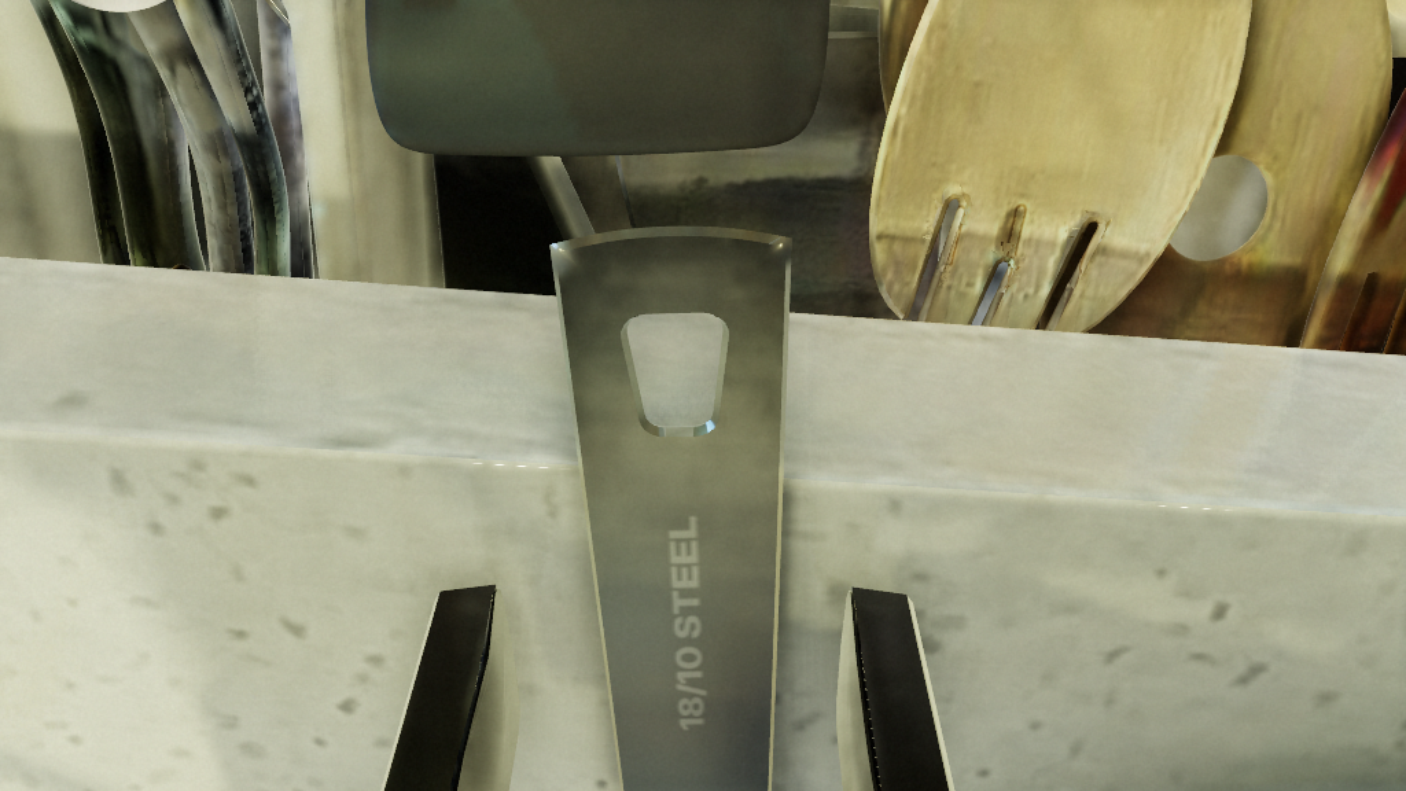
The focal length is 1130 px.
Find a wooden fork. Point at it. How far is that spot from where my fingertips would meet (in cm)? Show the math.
Where the fingertips would meet: pixel (674, 641), depth ≈ 12.9 cm
Wooden fork: pixel (1143, 128), depth ≈ 20.0 cm
Forward = object depth - fingertip depth = 20.0 - 12.9 = 7.1 cm
Right of the fingertips ≈ 8.1 cm
Down from the fingertips ≈ -7.5 cm
Total distance = √(forward² + right² + down²) = √(7.1² + 8.1² + (-7.5)²) = 13.1 cm
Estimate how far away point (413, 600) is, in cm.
13.7
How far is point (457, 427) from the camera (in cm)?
12.9
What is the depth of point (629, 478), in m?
0.12
